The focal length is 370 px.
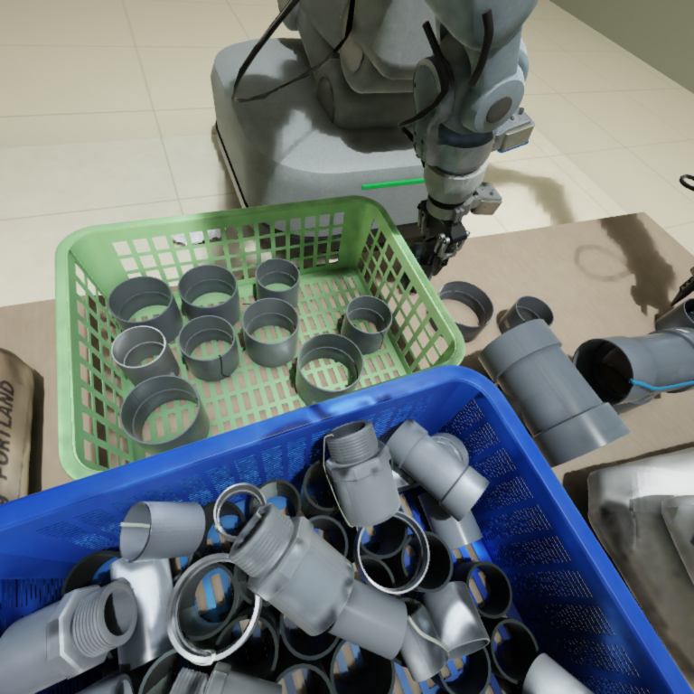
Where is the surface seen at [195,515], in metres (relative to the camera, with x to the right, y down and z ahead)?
(-0.143, 0.160, 0.346)

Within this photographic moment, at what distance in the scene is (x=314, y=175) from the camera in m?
0.704

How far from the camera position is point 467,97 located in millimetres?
350

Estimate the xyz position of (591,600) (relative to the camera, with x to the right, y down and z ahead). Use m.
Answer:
(0.231, 0.240, 0.346)

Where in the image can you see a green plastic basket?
(80, 248)

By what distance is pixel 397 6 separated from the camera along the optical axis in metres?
0.492

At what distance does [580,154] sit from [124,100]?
1.620 m

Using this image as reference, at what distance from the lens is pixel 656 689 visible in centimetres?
30.6

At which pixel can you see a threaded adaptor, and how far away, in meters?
(35, 657), 0.266 meters

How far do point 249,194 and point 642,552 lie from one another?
2.871ft

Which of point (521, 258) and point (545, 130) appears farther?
point (545, 130)

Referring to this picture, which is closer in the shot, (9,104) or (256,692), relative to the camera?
(256,692)

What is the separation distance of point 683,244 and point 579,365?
3.235 ft

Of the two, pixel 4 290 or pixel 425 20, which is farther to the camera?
pixel 4 290

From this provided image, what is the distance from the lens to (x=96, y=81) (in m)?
1.167

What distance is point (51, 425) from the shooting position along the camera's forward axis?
478mm

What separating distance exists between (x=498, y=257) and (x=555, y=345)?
1.103 ft

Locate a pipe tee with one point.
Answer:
(450, 476)

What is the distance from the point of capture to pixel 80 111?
1074 millimetres

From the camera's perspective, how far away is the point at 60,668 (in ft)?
0.873

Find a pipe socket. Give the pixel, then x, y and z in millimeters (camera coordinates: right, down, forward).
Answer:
(383, 314), at (60, -53, 602)
